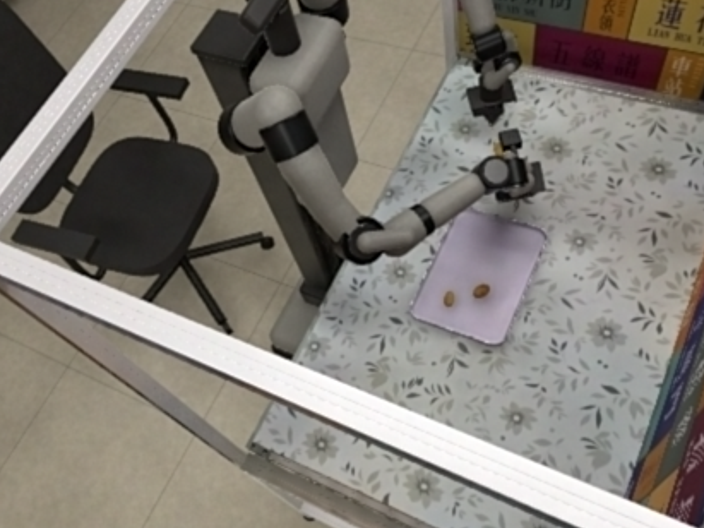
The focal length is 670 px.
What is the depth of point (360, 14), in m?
3.00
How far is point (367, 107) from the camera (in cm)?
274.7
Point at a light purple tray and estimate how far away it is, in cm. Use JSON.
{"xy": [504, 261], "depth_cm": 147.2}
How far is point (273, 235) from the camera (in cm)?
255.6
